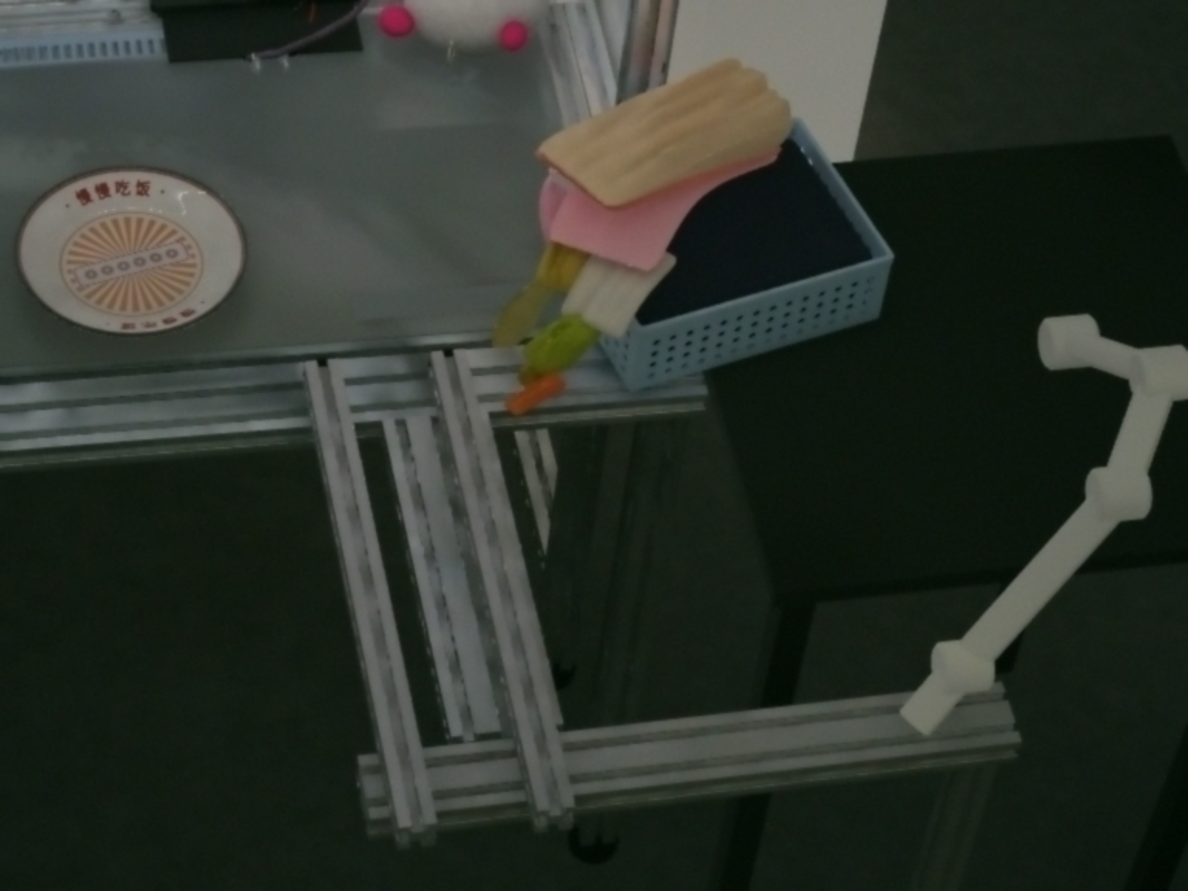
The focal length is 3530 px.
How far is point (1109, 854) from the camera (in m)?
3.66
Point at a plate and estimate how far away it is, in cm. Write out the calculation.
Position in the image: (98, 240)
Endpoints: (12, 250), (249, 250)
Span in pixels = 249 - 12 = 237 px
True span ≈ 19.9 cm
Distance from the camera = focal length × true span / span in pixels = 3530 × 19.9 / 237 = 296.4 cm
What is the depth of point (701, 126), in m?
2.94
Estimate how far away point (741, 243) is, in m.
3.00
